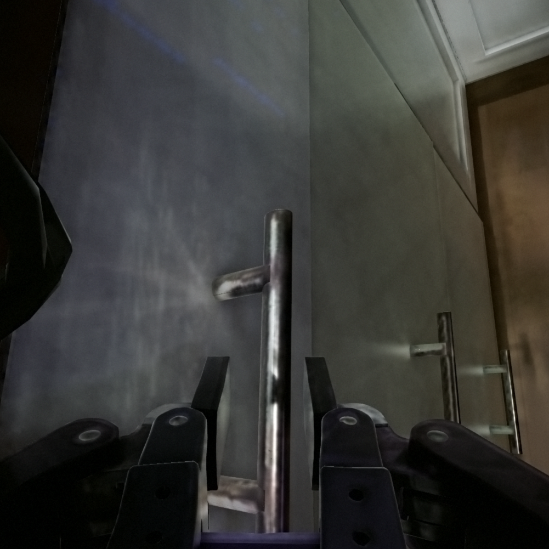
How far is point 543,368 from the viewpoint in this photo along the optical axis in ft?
2.626

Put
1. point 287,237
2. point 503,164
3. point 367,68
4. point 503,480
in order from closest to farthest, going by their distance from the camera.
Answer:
point 503,480, point 287,237, point 367,68, point 503,164

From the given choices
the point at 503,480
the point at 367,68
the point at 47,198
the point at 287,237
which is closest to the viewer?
the point at 47,198

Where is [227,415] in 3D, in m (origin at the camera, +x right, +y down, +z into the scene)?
(-0.014, 0.043, 0.135)

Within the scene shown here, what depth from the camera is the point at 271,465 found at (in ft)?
0.469

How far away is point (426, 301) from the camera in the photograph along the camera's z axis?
42.4cm

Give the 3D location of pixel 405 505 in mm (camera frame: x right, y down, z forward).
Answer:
(27, 48, 93)

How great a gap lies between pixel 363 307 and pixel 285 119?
0.434 feet

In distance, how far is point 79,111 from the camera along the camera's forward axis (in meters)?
0.142

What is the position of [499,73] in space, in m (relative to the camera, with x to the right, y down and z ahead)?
(0.487, -0.436, 0.974)

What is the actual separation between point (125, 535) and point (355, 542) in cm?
3.2

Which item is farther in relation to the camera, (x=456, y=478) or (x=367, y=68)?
(x=367, y=68)

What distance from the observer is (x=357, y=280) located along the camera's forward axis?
300 millimetres

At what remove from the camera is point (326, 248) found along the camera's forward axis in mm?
270

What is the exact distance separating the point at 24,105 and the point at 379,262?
26.6 centimetres

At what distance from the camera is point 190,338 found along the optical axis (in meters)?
0.166

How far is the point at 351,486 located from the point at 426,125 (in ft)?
1.785

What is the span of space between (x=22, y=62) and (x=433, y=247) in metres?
0.423

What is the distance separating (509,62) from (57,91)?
0.885m

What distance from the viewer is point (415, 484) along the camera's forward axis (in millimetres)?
92

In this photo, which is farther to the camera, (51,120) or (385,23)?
(385,23)

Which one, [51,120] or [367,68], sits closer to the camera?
[51,120]

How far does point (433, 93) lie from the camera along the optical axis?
2.118ft
